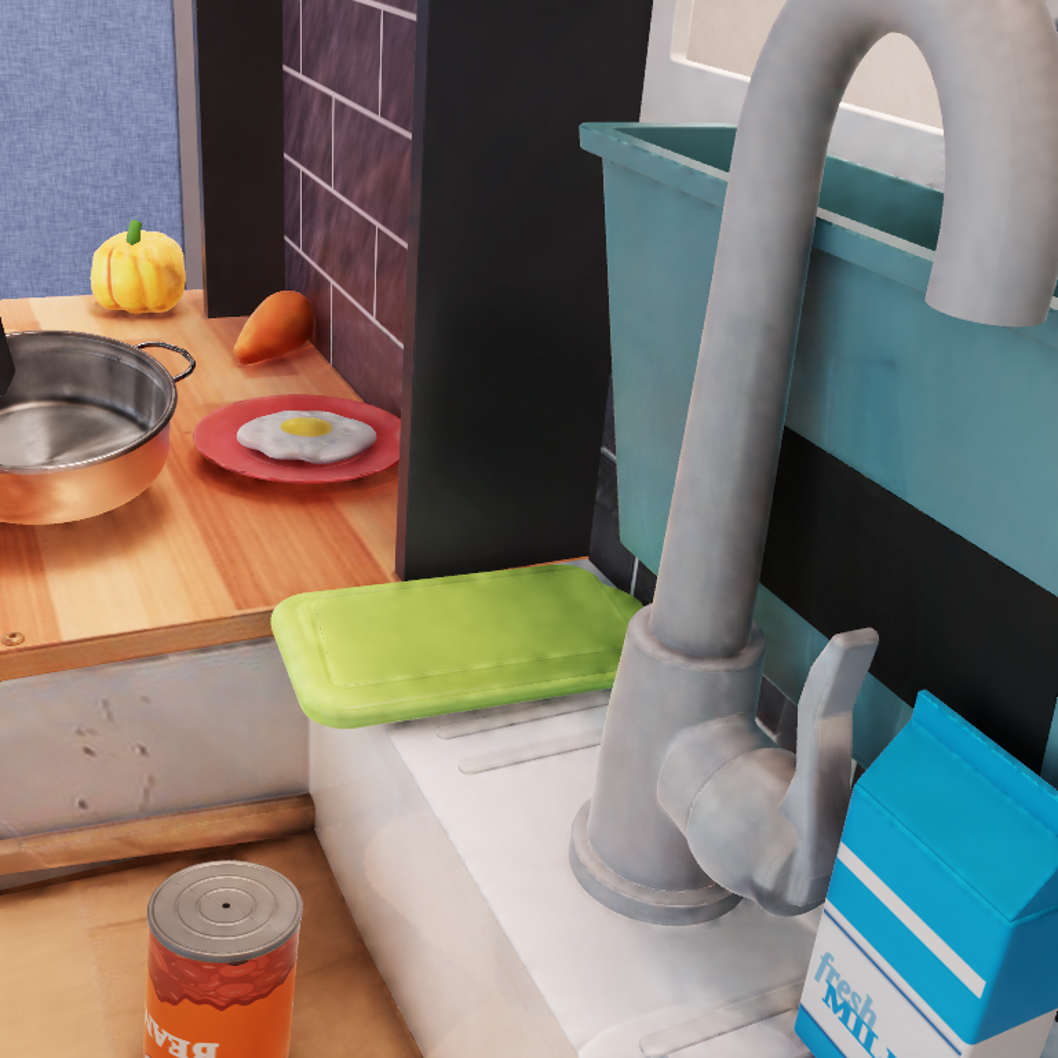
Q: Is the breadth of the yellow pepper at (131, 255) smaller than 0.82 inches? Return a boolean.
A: False
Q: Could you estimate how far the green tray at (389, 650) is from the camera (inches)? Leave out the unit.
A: 16.0
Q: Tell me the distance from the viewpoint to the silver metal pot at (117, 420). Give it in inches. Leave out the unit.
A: 20.3
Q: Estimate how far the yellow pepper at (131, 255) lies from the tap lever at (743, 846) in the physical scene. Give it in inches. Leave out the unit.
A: 21.5
